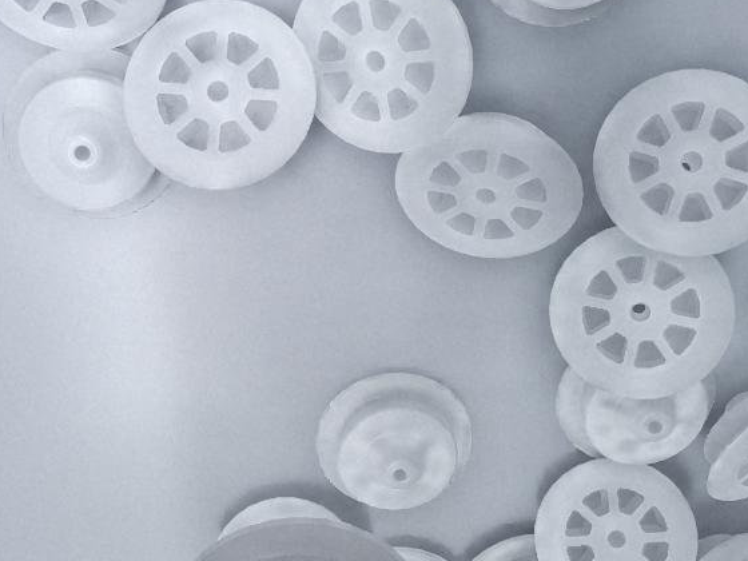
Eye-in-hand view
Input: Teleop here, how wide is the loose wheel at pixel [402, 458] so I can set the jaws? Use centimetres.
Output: 2.8 centimeters
